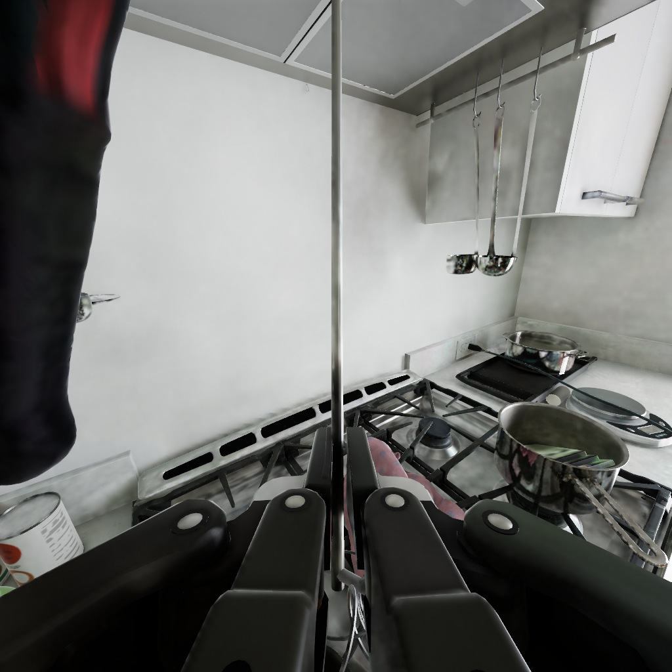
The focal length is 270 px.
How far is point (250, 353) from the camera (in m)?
0.613
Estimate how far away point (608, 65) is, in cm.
53.0
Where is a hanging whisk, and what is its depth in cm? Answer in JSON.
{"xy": [336, 242], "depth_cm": 9.6}
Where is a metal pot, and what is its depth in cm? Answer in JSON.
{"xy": [562, 430], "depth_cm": 52.6}
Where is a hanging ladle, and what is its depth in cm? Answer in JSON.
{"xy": [483, 262], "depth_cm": 57.6}
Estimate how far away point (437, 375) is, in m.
0.979
